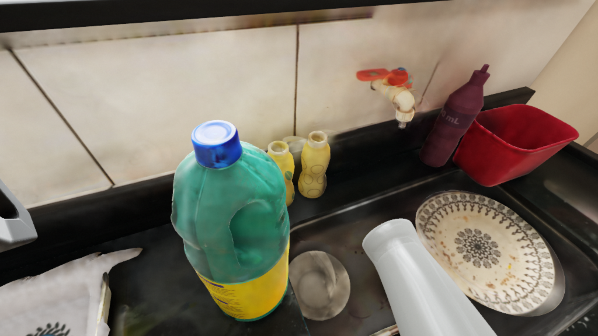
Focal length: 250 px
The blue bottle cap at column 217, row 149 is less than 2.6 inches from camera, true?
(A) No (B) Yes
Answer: (A)
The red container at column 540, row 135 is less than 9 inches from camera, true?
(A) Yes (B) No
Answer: (B)
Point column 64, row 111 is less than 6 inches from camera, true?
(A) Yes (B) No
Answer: (B)
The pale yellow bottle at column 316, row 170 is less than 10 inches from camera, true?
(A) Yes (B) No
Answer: (B)
